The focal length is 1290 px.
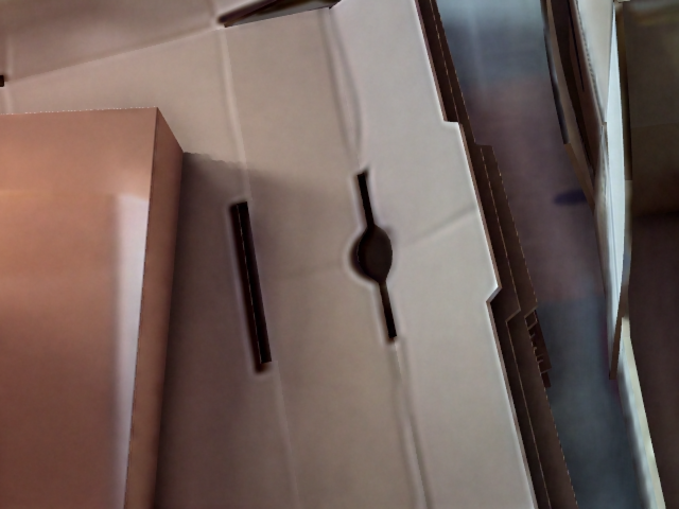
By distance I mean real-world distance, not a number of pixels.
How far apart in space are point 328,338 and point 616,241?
0.081 meters

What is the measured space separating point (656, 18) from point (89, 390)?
0.159m

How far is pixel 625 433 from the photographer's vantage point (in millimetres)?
353

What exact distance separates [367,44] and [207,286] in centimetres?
8.2

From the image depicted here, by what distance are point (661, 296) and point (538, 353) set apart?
43 mm

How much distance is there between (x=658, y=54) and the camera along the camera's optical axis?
0.982ft

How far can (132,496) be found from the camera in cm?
30.8

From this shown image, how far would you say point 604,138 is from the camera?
0.327m

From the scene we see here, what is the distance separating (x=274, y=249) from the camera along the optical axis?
349 mm

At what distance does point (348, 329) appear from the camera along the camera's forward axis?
336 millimetres

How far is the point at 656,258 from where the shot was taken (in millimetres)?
368

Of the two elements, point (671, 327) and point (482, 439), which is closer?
point (482, 439)

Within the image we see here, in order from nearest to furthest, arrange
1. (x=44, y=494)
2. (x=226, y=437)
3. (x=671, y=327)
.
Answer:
(x=44, y=494) → (x=226, y=437) → (x=671, y=327)

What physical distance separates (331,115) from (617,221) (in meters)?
0.100

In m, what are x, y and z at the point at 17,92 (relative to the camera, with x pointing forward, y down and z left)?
(0.382, -0.048, 0.096)

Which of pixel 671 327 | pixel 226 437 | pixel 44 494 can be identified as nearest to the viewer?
pixel 44 494

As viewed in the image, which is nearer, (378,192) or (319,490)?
(319,490)

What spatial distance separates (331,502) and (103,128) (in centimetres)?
11.5

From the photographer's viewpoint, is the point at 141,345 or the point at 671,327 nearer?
the point at 141,345

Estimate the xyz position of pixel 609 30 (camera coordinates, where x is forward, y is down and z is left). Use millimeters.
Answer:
(299, -52, -63)

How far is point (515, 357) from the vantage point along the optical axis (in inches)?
12.69

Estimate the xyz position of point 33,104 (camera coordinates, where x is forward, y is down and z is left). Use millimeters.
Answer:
(380, -44, 90)

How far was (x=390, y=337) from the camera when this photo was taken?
1.100ft
